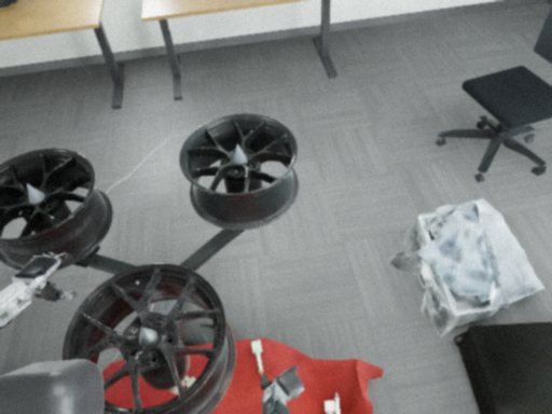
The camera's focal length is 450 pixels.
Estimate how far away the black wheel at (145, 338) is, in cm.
130.2
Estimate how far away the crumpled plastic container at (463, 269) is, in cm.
231.4
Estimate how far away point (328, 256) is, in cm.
262.0
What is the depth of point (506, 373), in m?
1.944
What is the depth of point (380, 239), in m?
2.675
